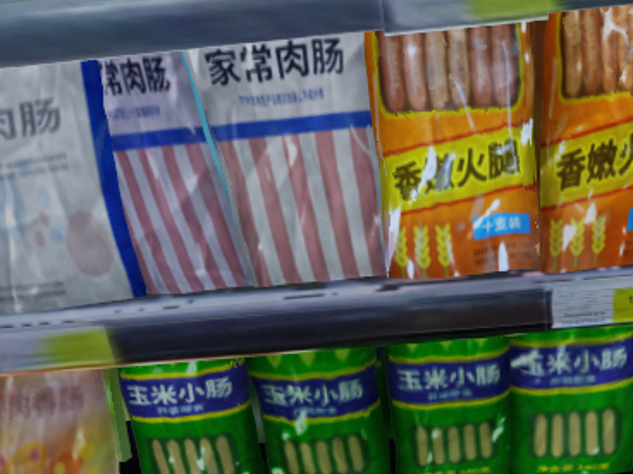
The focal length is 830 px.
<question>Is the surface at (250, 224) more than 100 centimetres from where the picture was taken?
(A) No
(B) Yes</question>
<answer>A</answer>
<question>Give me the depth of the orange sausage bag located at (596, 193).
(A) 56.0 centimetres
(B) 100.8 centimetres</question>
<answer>A</answer>
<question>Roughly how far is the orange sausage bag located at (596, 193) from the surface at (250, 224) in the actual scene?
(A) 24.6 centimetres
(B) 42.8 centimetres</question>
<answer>A</answer>
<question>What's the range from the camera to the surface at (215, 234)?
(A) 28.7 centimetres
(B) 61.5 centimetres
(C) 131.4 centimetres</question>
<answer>B</answer>
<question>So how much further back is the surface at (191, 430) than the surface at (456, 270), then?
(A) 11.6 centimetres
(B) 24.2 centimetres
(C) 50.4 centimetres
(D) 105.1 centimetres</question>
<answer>A</answer>
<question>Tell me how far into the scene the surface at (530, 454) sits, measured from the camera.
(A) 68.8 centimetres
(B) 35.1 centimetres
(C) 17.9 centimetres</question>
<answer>A</answer>
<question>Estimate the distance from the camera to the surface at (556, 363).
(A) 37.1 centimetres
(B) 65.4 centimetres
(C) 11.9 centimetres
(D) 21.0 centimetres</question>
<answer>B</answer>
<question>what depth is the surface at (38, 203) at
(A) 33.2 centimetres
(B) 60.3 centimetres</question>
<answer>B</answer>
